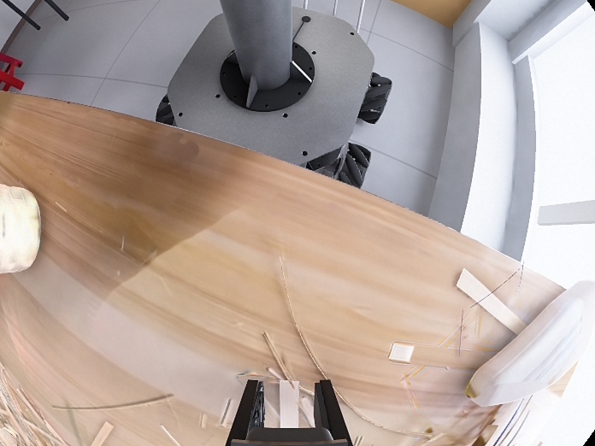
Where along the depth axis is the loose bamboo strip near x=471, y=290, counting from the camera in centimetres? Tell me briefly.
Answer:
Estimated at 15.0 cm.
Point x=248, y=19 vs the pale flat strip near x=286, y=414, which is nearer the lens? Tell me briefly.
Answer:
The pale flat strip near x=286, y=414 sits closer.
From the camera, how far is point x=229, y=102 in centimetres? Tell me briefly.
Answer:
About 58.1 cm from the camera.
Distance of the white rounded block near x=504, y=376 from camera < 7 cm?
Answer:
No.
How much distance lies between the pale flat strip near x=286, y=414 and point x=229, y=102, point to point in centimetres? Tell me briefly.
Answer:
Roughly 64.3 cm in a straight line.
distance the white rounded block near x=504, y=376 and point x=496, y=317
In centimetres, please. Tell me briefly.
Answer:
Straight line: 5.0 cm.
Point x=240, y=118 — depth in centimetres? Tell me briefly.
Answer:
That's 58.1 cm.
